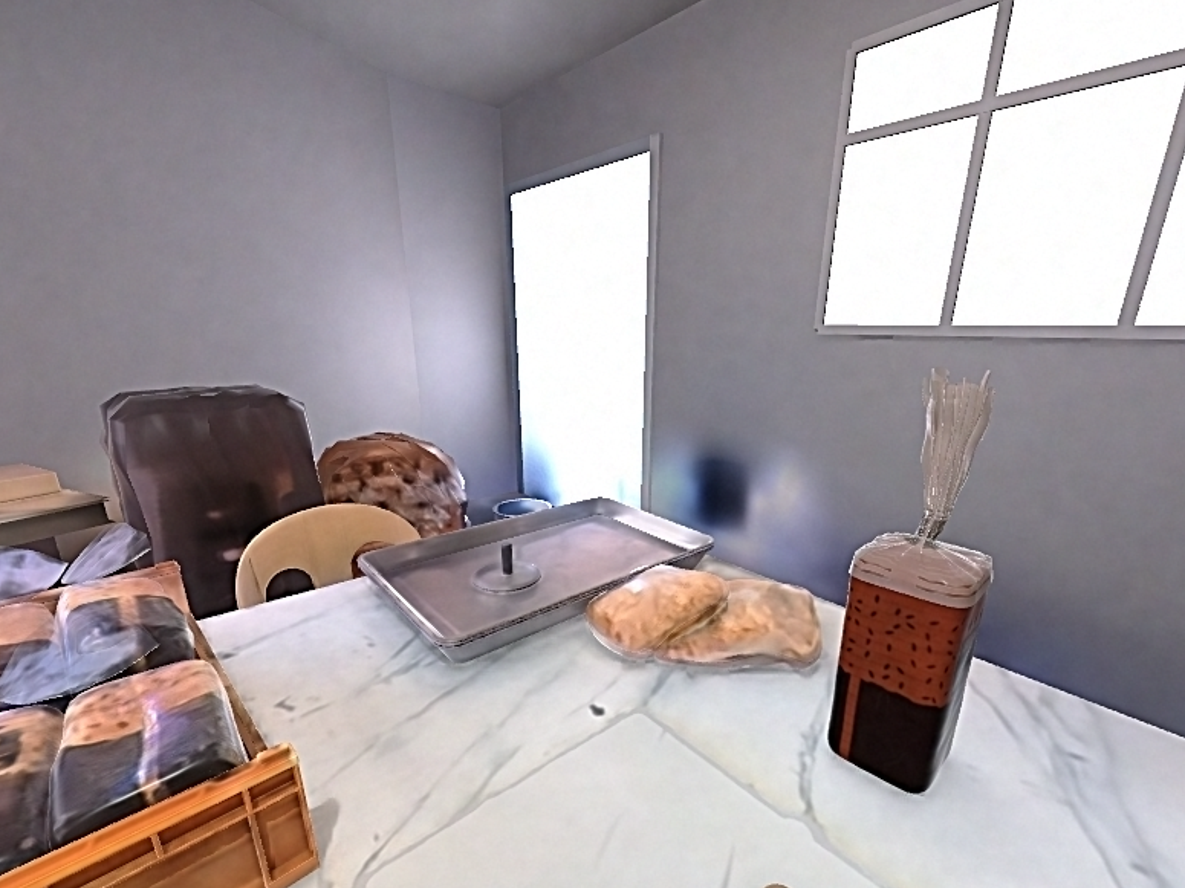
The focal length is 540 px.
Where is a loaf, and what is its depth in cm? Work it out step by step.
Pixel: (879, 714)
Endpoints: (872, 774), (969, 376)
Size in pixels = √((969 - 872)² + (774 - 376)²) = 410 px
Physical size ≈ 41.1 cm
Distance = focal length × physical size / size in pixels = 540 × 41.1 / 410 = 54.1 cm
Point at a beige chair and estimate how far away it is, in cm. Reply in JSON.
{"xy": [311, 550], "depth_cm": 110.1}
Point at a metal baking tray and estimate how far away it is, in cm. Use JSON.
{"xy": [520, 630], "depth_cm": 79.9}
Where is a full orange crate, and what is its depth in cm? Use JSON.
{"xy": [146, 884], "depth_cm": 38.5}
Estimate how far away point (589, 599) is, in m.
0.878
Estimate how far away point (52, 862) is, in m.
0.341
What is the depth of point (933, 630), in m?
0.498
